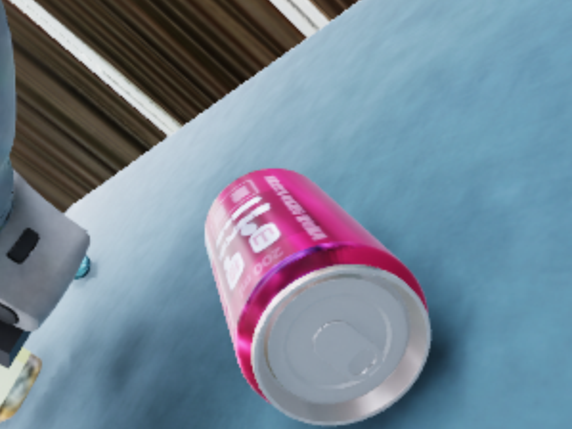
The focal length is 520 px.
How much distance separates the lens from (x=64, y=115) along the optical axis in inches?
51.38

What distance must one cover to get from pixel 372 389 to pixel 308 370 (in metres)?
0.02

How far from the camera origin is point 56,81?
4.107ft

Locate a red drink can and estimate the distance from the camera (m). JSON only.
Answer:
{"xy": [282, 307], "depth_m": 0.136}

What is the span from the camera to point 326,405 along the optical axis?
0.496ft

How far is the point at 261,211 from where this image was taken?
0.551 ft

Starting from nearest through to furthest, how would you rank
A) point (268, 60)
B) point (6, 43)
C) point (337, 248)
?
point (337, 248) < point (6, 43) < point (268, 60)

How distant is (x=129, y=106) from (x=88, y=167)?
22.7cm

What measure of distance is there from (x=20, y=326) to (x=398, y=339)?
0.689ft

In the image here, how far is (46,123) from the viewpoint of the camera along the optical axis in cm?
131.2

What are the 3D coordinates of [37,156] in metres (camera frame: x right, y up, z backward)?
(-0.693, 0.162, -1.364)

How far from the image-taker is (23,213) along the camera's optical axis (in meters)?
0.27

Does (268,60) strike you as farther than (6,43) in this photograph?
Yes

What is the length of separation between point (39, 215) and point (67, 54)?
109.6 cm

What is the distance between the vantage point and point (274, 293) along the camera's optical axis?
5.28 inches

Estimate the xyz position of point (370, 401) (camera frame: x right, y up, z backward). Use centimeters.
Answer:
(2.2, -5.1, -15.2)

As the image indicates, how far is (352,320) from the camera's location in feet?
0.47
